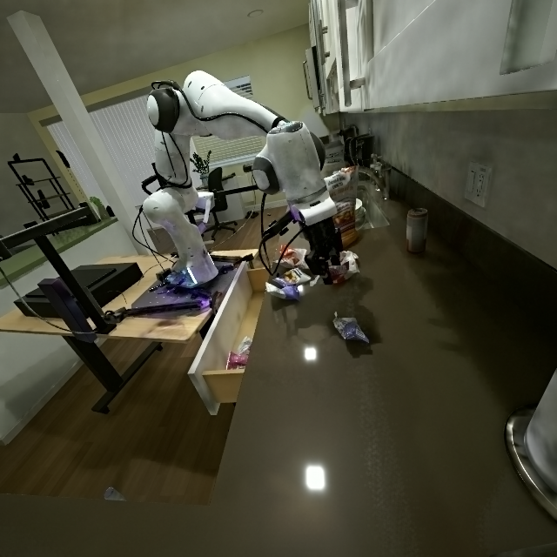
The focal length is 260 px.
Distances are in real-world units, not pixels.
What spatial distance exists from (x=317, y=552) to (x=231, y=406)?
1354 mm

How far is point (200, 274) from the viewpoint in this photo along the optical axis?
1.085 m

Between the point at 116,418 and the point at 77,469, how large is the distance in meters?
0.290

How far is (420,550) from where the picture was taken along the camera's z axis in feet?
0.999

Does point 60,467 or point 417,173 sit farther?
point 60,467

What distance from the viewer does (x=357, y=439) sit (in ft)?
1.377

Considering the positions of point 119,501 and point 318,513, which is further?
point 119,501

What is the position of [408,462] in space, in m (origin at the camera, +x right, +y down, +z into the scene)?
(0.190, 0.268, 0.379)

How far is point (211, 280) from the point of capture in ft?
3.662

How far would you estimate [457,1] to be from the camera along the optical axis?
14.3 centimetres

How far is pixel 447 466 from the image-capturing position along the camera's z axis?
36.6 centimetres

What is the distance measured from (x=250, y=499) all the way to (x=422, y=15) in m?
0.567

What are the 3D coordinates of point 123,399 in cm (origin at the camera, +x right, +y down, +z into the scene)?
(-106.6, 82.7, 178.4)

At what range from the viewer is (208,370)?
0.736 meters

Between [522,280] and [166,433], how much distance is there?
1.743 metres

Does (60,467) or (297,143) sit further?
(60,467)

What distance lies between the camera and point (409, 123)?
115.1cm
